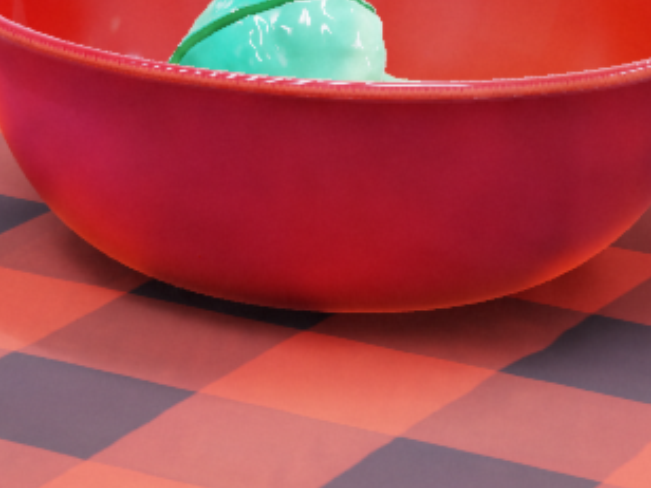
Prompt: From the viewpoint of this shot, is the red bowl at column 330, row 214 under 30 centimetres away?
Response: no

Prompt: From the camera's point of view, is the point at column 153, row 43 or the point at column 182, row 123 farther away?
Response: the point at column 153, row 43

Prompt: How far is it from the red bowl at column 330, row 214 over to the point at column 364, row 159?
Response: about 1.4 centimetres

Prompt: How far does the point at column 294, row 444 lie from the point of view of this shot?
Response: about 71.2 centimetres

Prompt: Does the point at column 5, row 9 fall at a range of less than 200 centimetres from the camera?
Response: yes

